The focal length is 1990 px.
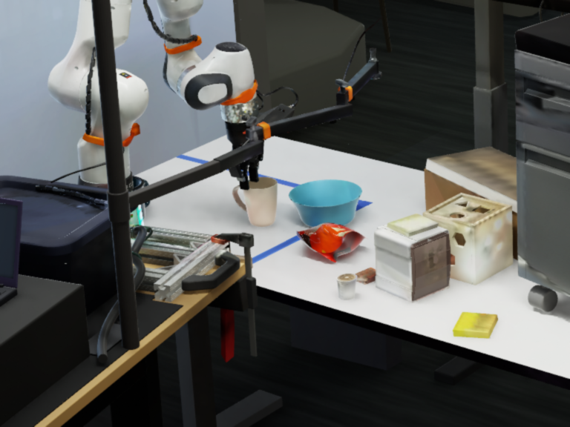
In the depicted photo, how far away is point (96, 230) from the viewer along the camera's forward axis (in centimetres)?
398.5

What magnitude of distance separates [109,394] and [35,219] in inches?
19.40

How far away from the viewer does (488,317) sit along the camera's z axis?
415.3cm

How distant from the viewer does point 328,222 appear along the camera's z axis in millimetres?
4527

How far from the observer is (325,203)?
15.706 feet

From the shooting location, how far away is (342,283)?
428.4 centimetres

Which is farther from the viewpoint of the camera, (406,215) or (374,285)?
(406,215)

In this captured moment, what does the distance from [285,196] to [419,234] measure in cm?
69.6

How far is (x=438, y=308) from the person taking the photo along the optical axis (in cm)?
424.1

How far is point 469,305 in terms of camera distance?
424.2cm

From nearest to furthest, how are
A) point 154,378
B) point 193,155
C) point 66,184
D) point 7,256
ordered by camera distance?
point 7,256 < point 66,184 < point 154,378 < point 193,155

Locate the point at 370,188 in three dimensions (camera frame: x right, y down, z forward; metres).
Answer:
(0.211, -0.061, 4.901)

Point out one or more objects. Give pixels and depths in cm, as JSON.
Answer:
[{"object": "red snack bag", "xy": [347, 238], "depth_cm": 446.8}, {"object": "wooden shape sorter cube", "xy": [493, 237], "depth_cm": 434.8}, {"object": "blue bowl", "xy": [333, 203], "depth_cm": 478.5}, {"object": "yellow block", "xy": [484, 330], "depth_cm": 409.8}, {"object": "small tapered container", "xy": [344, 292], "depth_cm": 429.5}, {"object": "beige cup", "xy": [255, 199], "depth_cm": 467.4}]

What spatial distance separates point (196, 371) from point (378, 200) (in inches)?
29.01

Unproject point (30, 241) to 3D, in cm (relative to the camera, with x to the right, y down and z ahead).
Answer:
(-50.3, 5.5, 392.8)

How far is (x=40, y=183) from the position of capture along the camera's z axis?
4227 mm

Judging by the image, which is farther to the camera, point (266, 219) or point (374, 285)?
point (266, 219)

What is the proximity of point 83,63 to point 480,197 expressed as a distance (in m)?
0.957
